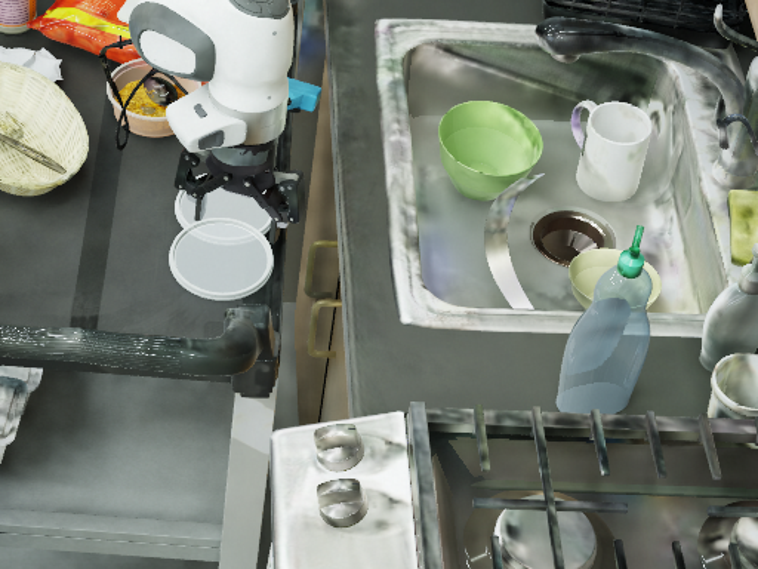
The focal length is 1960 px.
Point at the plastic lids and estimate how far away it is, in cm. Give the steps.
Pixel: (210, 242)
Opposite edges: (168, 259), (273, 259)
Apparent span = 273 − 168 = 105 px
Physical span ≈ 12.1 cm
Distance = focal length × physical span ÷ apparent span = 1960 × 12.1 ÷ 105 = 225.9 cm
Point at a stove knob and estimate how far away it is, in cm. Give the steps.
Pixel: (341, 503)
Opposite edges: (316, 503), (368, 503)
Apparent span = 368 − 316 = 52 px
Physical span ≈ 5.0 cm
Distance = focal length × physical span ÷ apparent span = 1960 × 5.0 ÷ 52 = 188.5 cm
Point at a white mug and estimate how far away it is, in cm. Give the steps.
Pixel: (615, 163)
Opposite edges: (608, 202), (613, 102)
Apparent span = √((613 − 608)² + (202 − 102)²) = 100 px
Physical span ≈ 13.0 cm
Distance = focal length × physical span ÷ apparent span = 1960 × 13.0 ÷ 100 = 254.8 cm
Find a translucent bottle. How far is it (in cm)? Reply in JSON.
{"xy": [594, 365], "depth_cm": 205.6}
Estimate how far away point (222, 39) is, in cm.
207.1
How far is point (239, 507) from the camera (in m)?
2.336
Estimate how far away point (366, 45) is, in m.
2.530
